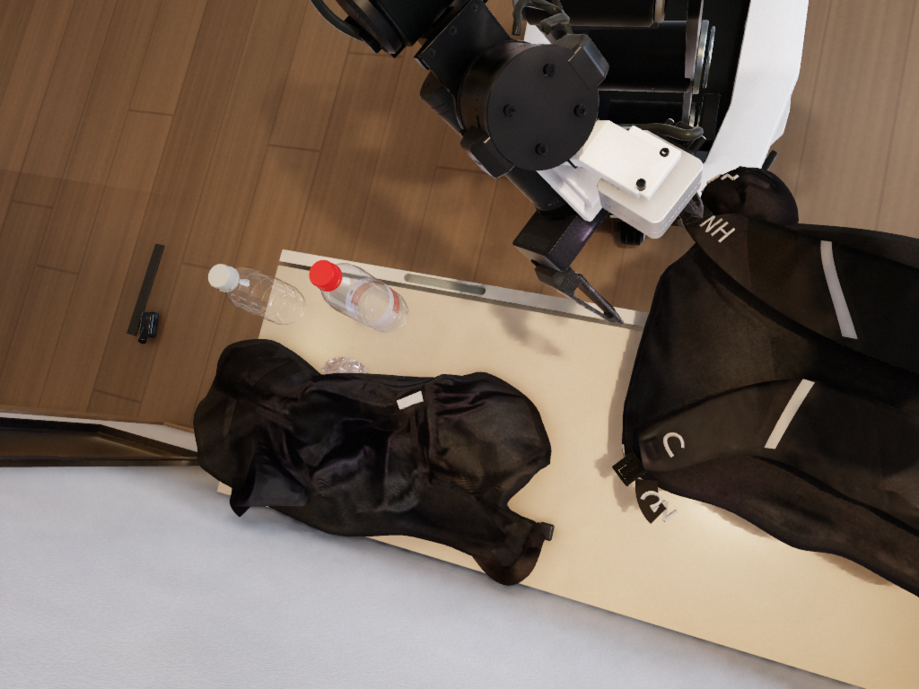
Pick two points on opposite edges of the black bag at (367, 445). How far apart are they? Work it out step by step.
Actual span ~ 43.3 cm
Edge pixels: (200, 402), (524, 486)
Span in the image = sqrt((524 - 200)**2 + (486 - 402)**2) = 335 px
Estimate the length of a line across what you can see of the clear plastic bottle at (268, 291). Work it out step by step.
Actual span ~ 5.8 cm
Edge pixels: (256, 316), (276, 277)
Span in the image = sqrt((276 - 256)**2 + (316 - 277)**2) = 44 px
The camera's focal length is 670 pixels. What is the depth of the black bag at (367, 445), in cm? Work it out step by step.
Distance = focal length * actual span / span in the image = 670 * 43.3 / 335 = 86.6 cm
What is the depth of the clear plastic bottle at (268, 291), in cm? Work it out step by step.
Distance = focal length * actual span / span in the image = 670 * 5.8 / 44 = 88.3 cm
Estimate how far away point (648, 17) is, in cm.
63.5
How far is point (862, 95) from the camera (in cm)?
144.6
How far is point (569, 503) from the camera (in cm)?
83.9
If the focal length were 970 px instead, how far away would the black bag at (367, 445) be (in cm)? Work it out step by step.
Distance = focal length * actual span / span in the image = 970 * 43.3 / 335 = 125.4 cm
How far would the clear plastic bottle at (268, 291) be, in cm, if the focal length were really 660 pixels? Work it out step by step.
Distance = focal length * actual span / span in the image = 660 * 5.8 / 44 = 87.0 cm
